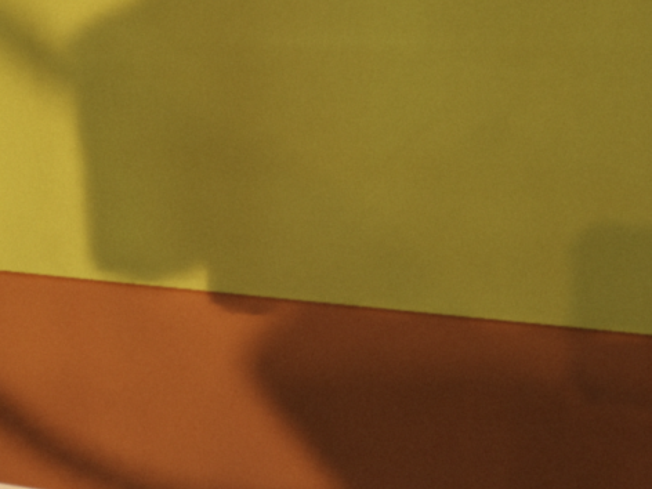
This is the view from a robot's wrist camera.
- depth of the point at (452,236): 129 mm
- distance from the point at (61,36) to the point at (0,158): 20 mm
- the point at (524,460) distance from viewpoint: 137 mm
